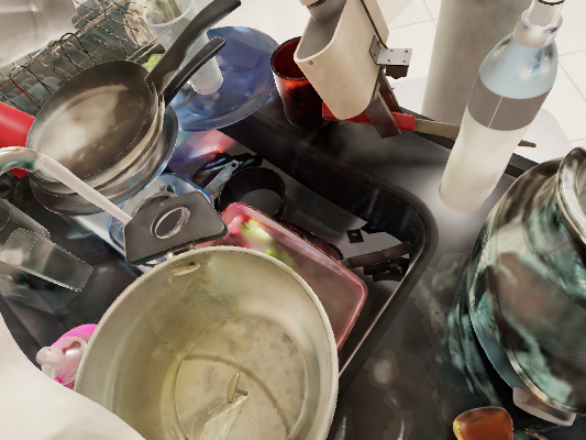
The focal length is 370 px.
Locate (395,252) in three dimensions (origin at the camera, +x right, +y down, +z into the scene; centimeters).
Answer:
(14.5, 4.6, 52.8)

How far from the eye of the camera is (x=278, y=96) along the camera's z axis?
24.80 inches

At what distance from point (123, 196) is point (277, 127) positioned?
252 mm

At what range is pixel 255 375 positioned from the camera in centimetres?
31.4

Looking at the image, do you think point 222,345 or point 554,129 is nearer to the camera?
point 222,345

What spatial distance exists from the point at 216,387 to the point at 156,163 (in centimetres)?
33.1

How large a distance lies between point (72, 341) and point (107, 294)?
22.6cm

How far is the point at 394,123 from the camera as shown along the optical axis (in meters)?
0.47

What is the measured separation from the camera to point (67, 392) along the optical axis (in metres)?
0.22

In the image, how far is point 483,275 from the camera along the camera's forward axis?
334 millimetres

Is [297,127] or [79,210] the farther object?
[297,127]

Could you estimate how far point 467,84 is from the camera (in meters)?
0.70

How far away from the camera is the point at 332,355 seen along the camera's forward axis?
0.756 ft

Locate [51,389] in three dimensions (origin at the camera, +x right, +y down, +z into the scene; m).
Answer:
(-0.144, 0.101, 0.224)

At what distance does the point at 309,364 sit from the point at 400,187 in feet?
0.96

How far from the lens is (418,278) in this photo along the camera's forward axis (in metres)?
0.45
